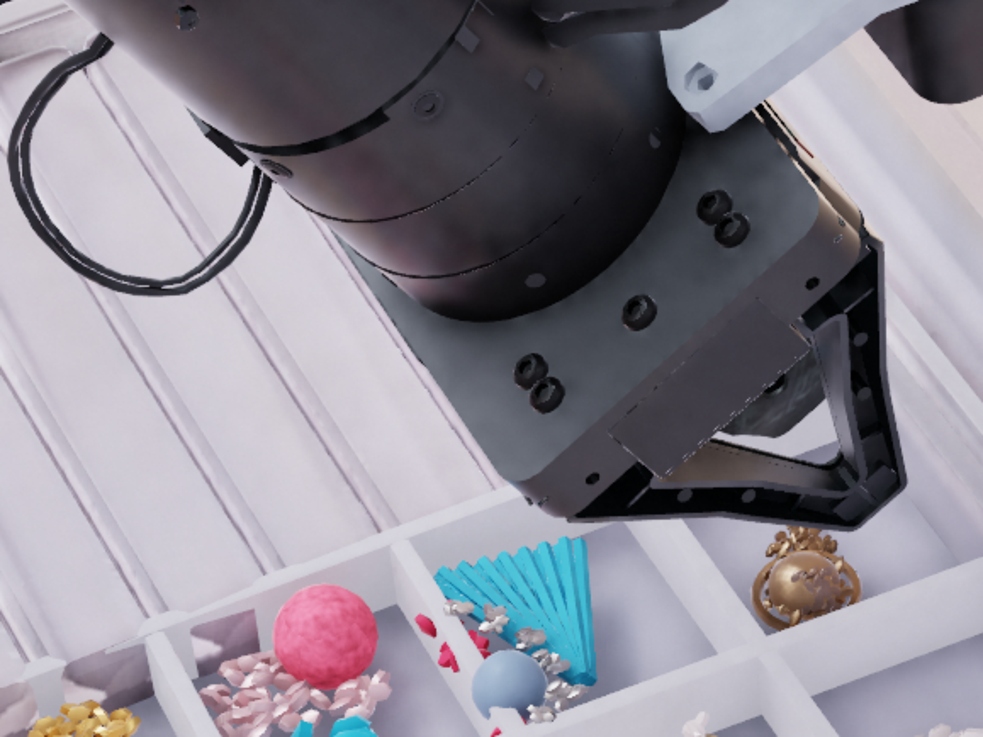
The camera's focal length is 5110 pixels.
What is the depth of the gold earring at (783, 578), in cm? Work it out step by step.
True size ≈ 1.7 cm
Edge pixels: (750, 591), (843, 557)
Size in pixels = √((843 − 750)² + (591 − 557)²) = 99 px
Distance from the camera = focal length × true size ÷ size in pixels = 5110 × 1.7 ÷ 99 = 87.7 cm
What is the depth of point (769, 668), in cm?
86.7
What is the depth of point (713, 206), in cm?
77.9
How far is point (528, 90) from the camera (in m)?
0.761
